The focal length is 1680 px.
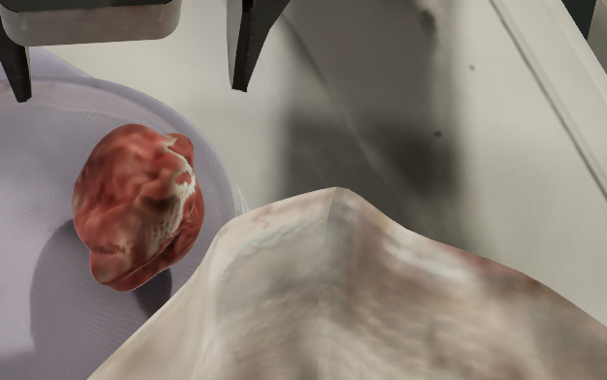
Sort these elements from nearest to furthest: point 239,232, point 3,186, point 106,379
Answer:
1. point 106,379
2. point 239,232
3. point 3,186

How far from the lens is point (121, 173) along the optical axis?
0.566 meters

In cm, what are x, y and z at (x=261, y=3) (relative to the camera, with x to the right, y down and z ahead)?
(-1.2, -5.4, 49.0)

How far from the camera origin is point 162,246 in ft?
1.827

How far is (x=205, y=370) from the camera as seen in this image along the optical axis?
1.788 feet

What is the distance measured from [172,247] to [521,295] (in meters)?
0.119

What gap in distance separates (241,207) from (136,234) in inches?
2.67

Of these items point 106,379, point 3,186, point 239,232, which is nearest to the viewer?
point 106,379

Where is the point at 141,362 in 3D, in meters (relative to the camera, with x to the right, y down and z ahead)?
(-0.050, 0.053, 0.518)

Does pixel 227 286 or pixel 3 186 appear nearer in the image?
pixel 227 286

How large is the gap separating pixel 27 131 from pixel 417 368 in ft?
0.586

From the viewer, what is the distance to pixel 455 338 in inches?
21.50

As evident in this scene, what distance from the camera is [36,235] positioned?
0.599 metres

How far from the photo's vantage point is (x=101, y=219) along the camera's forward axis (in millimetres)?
558

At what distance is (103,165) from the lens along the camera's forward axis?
573 mm

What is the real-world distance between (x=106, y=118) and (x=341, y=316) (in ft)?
0.427

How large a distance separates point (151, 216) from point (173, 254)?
0.018m

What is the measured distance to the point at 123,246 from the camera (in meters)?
0.554

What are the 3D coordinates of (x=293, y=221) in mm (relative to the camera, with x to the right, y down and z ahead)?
(-3, 10, 556)

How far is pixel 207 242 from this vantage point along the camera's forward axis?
600mm

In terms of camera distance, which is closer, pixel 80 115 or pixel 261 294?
pixel 261 294

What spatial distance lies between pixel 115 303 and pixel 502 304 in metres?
0.137
